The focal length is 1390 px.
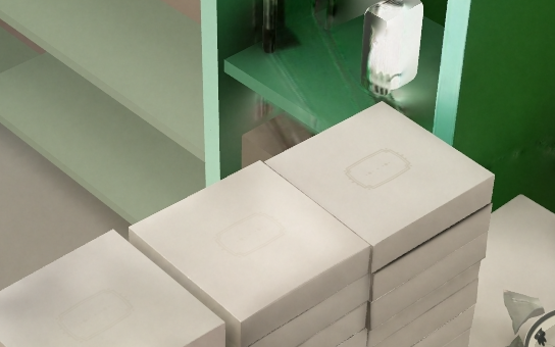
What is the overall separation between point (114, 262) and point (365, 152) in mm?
349

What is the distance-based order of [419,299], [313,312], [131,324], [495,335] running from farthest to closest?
[495,335] → [419,299] → [313,312] → [131,324]

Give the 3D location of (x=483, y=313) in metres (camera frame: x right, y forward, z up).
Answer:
(0.289, 1.962, -0.197)

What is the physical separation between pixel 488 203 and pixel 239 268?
13.41 inches

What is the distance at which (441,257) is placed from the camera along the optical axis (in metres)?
1.655

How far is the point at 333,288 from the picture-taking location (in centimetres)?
154.0

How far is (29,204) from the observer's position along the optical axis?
328.3 centimetres

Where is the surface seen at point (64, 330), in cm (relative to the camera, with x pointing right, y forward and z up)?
(-22.0, 143.8, -16.2)

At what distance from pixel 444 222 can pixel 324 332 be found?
192 millimetres

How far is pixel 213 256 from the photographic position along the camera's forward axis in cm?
152.3

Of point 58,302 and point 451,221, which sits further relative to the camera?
point 451,221

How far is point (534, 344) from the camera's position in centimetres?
184.3

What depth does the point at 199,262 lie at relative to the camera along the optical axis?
1515 mm

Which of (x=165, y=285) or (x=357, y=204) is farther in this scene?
(x=357, y=204)

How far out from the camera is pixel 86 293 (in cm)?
147.9

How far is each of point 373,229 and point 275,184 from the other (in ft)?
0.436

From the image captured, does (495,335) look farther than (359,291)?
Yes

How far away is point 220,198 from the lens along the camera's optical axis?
1.602 meters

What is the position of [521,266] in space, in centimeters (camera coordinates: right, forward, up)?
(35.7, 203.9, -13.6)

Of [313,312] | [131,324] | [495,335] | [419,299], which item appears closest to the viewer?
[131,324]

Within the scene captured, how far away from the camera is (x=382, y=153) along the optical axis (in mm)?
1677

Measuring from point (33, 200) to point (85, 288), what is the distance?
1.848 m

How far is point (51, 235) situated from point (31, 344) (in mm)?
1799
